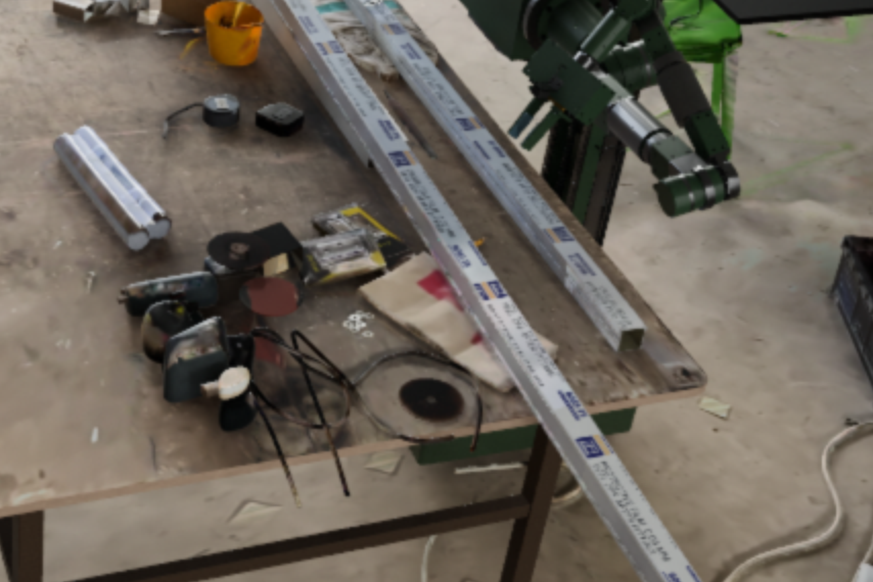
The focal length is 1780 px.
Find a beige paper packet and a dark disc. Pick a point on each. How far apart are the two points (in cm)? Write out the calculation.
Beige paper packet: at (442, 317), depth: about 288.0 cm
Dark disc: at (442, 393), depth: about 274.3 cm
Gap in the image plane: about 11.5 cm
Depth gap = 288.0 - 274.3 = 13.7 cm
Total distance = sqrt(gap in the image plane^2 + depth gap^2) = sqrt(11.5^2 + 13.7^2) = 17.9 cm
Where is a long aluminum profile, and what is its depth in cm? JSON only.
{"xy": [647, 531], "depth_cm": 249.0}
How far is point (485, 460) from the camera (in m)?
3.89
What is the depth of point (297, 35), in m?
3.47
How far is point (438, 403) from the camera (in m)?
2.72
